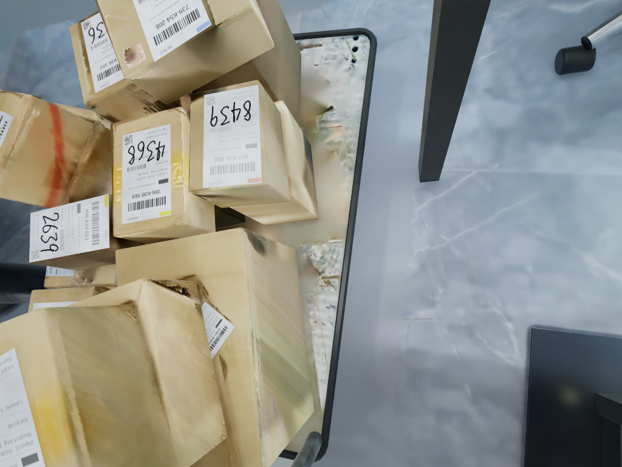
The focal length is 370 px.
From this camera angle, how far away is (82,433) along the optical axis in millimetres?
265

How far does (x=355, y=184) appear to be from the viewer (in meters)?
0.684

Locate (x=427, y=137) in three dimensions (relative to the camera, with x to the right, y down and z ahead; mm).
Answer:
(190, -157, 605)

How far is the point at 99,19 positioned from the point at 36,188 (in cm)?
26.2

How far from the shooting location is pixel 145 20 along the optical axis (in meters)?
0.427

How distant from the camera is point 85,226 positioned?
51.9 centimetres

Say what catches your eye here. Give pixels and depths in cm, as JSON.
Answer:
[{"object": "parcel", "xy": [192, 427], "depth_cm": 37.4}]

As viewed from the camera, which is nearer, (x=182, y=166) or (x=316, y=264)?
(x=182, y=166)

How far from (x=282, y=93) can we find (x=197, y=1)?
229 millimetres

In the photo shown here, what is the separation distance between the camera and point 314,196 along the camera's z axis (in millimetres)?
683

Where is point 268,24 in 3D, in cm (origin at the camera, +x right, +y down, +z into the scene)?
(-6.6, -32.2, 57.1)

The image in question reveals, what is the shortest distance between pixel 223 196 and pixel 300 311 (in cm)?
27.0

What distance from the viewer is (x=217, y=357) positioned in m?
0.448

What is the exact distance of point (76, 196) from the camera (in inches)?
22.92

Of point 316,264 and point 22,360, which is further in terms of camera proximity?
point 316,264

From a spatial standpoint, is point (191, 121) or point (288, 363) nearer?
point (191, 121)

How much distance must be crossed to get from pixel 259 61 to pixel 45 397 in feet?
1.530

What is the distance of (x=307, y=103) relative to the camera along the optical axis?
741 millimetres
